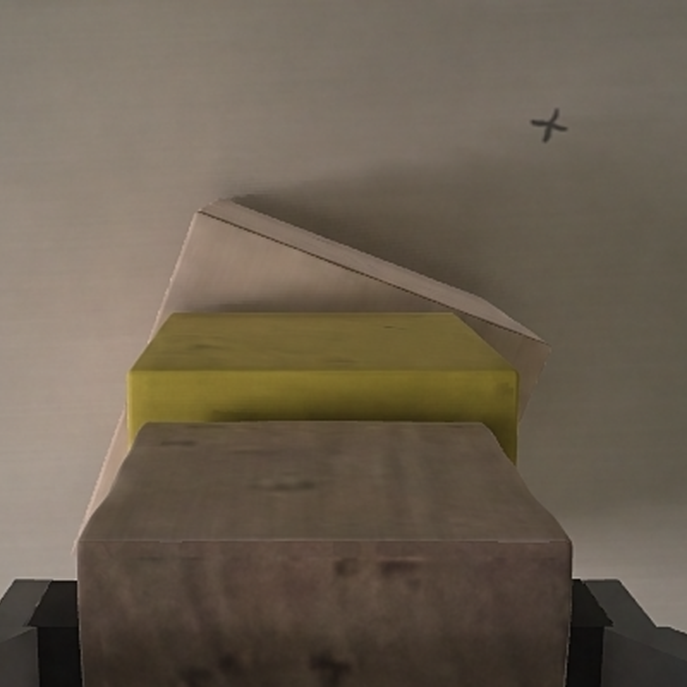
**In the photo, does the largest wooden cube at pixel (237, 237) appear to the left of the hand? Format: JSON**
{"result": true}

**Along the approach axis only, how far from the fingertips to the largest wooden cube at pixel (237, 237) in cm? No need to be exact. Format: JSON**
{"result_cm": 9}

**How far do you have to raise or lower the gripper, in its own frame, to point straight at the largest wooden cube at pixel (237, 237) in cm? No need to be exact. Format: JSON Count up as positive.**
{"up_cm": 5}

